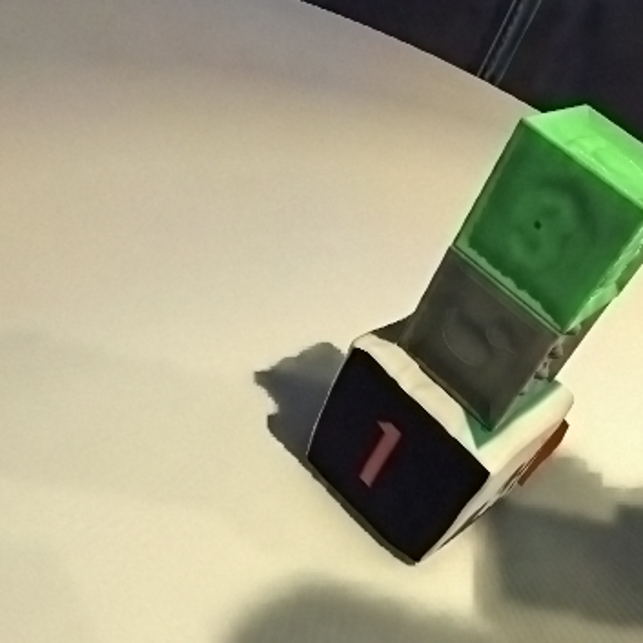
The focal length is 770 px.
sensor-to-spot at (428, 73) distance: 81 cm
range to the grey block at (476, 337): 29 cm
distance camera to the green block at (569, 184): 25 cm
the spot at (184, 447) z distance from camera: 34 cm
the spot at (436, 321) depth from viewpoint: 31 cm
distance camera to the spot at (188, 28): 68 cm
the green block at (569, 184) → the grey block at (476, 337) length: 7 cm
